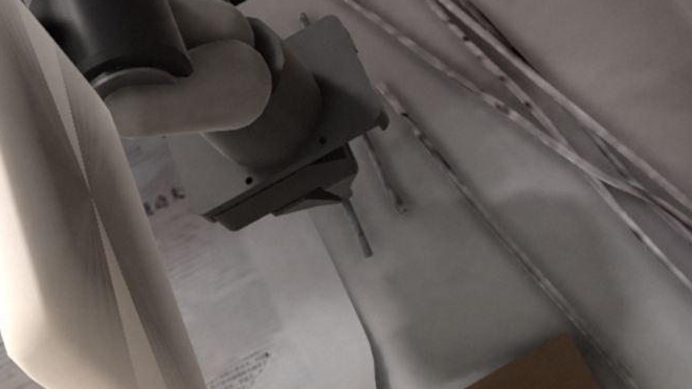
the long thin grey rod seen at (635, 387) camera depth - 0.630 m
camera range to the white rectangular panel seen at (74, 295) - 0.219 m
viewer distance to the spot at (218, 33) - 0.552 m
